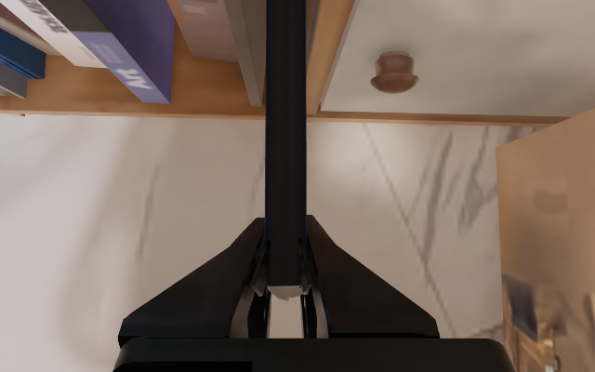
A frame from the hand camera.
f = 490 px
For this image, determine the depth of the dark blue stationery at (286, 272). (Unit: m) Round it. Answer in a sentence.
Along the camera's viewing axis, the dark blue stationery at (286, 272) is 0.14 m out.
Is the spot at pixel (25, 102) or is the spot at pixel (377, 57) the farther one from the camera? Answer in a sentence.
Depth comparison of the spot at pixel (25, 102) and the spot at pixel (377, 57): the farther is the spot at pixel (25, 102).
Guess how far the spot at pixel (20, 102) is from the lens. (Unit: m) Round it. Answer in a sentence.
The distance from the camera to the spot at pixel (20, 102) is 0.38 m.
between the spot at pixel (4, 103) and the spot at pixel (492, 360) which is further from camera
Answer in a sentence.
Of the spot at pixel (4, 103) and the spot at pixel (492, 360), the camera is farther from the spot at pixel (4, 103).
